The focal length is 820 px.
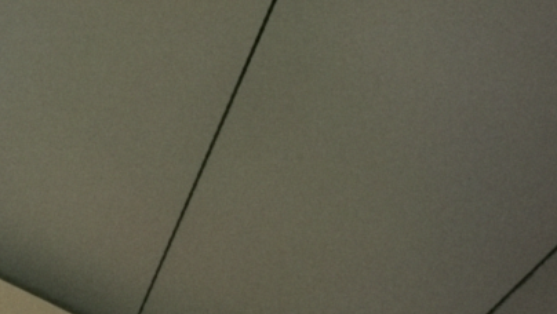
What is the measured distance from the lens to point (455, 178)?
93.1 centimetres

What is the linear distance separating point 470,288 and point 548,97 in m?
0.305

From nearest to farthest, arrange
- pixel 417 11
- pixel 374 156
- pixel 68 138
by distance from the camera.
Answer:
pixel 417 11, pixel 374 156, pixel 68 138

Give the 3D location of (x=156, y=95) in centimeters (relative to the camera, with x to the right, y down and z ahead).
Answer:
(-14.4, -7.3, 96.3)

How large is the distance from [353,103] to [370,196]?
0.446 ft

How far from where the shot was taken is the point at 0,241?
125.2 centimetres

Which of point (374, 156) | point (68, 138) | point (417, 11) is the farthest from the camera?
point (68, 138)

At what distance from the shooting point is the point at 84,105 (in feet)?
3.300

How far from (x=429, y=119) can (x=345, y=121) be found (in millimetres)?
90

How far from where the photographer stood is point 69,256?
4.027 feet

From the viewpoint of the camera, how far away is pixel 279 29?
0.857m

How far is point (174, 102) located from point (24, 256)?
462 millimetres

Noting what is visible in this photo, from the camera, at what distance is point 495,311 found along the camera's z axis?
1.059 meters

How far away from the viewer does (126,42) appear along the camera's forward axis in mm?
921

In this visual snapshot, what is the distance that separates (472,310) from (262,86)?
40.7 centimetres

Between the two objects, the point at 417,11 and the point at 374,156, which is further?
the point at 374,156

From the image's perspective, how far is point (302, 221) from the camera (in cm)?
104.0

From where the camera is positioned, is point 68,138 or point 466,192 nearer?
point 466,192

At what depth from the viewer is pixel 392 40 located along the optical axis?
0.833m

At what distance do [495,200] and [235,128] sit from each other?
301mm

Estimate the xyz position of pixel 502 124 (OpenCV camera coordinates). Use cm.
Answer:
(22.8, -3.3, 86.8)

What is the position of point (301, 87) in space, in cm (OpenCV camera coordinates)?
(2.4, -7.6, 90.0)
